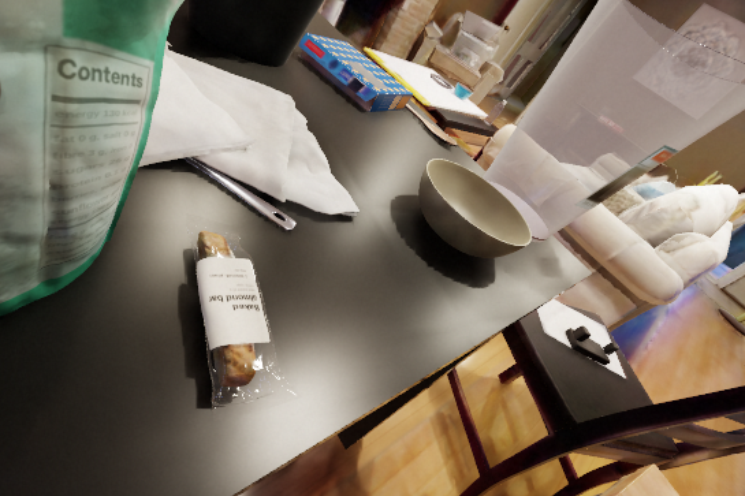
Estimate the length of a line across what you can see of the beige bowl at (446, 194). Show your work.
Actual span: about 14.5 cm
Edge pixels: (421, 177), (517, 250)
Span in pixels = sqrt((517 - 421)^2 + (250 - 177)^2) = 121 px
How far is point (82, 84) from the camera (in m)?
0.15
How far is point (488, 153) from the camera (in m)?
2.03
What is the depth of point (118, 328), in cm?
23.1
